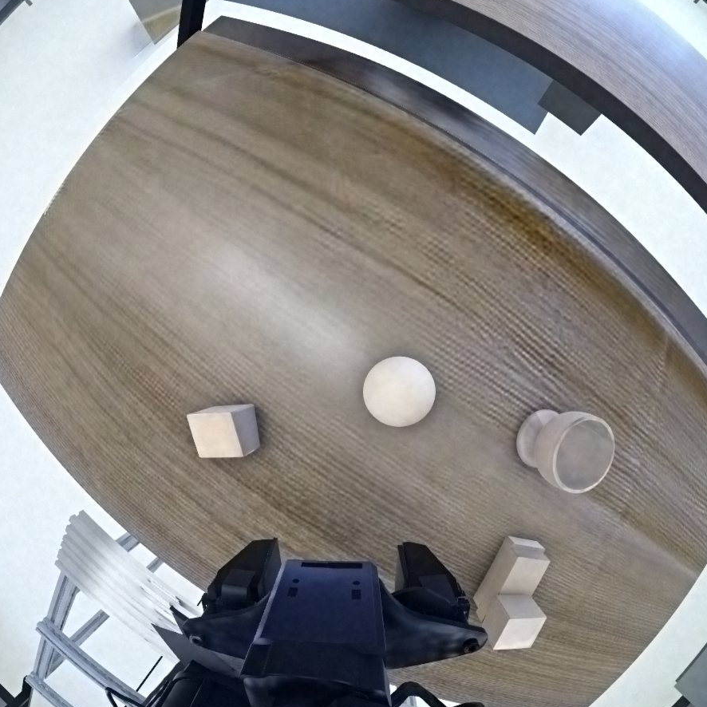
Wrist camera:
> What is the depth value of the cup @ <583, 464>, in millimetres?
196 mm.
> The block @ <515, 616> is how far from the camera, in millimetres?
175 mm.
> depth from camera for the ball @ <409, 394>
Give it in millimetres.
195 mm.
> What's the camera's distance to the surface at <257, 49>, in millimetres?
245 mm.
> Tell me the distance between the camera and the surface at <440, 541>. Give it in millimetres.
234 mm.
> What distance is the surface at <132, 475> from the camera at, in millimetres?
237 mm.
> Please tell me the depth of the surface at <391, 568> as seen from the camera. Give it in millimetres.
234 mm.
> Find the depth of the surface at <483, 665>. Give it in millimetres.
230 mm.
